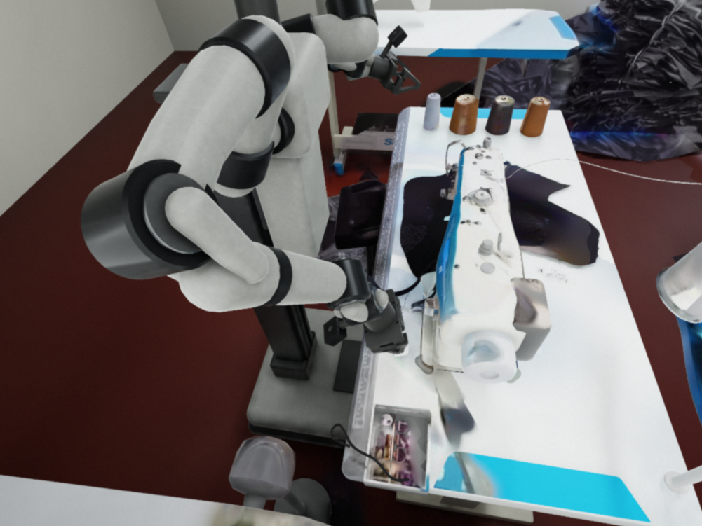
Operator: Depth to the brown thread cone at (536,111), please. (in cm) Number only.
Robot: 116.9
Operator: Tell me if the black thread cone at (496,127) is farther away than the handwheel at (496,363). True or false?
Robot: true
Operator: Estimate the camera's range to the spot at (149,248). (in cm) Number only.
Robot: 27.7
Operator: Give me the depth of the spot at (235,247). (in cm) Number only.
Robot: 31.8
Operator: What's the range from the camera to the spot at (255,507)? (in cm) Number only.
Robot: 80.0
